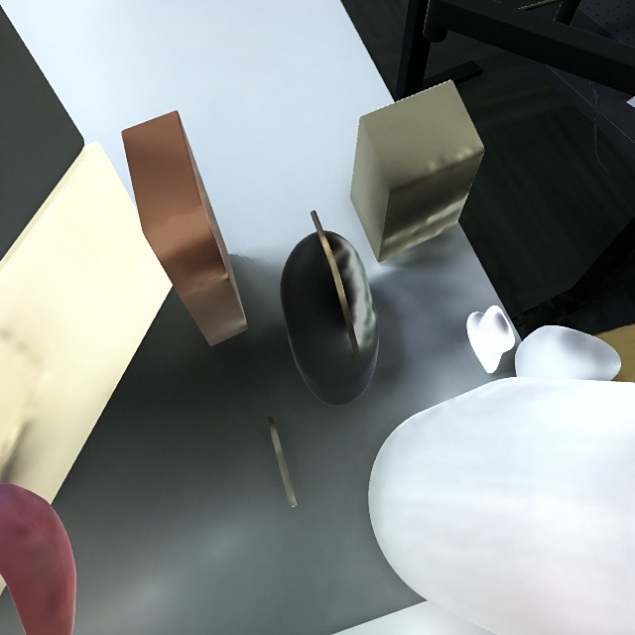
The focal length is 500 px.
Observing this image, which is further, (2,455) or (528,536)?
(2,455)

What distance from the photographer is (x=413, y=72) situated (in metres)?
1.736

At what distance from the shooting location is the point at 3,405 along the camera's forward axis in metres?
0.211

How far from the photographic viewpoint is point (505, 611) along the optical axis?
130 mm

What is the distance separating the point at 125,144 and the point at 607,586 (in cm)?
21.0

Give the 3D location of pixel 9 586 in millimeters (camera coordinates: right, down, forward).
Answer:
(-80, 70, 131)

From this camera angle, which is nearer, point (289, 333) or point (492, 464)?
point (492, 464)

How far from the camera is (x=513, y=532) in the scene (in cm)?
11.6

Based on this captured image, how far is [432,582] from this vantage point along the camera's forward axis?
0.600 feet

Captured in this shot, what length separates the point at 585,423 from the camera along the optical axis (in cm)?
11.0

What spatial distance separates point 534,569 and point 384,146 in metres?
0.217

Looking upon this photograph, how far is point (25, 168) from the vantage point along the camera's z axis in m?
0.188

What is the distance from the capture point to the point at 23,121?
7.08 inches

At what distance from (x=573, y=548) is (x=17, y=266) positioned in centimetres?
20.4

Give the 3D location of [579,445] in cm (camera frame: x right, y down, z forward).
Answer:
(5.5, 2.7, 10.5)

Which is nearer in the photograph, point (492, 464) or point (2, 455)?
point (492, 464)

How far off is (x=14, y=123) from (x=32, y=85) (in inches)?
0.60
